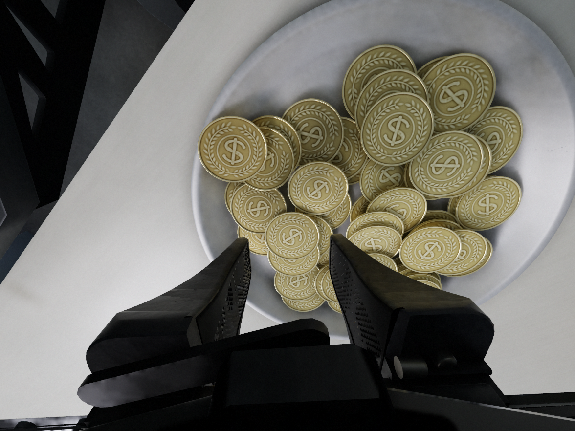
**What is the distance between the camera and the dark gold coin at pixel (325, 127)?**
Estimated at 116 mm.

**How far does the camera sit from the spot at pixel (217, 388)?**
The depth is 28 mm.

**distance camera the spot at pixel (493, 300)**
About 174 mm.

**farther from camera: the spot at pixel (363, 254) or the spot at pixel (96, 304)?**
I think the spot at pixel (96, 304).

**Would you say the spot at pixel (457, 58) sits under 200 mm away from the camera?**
yes

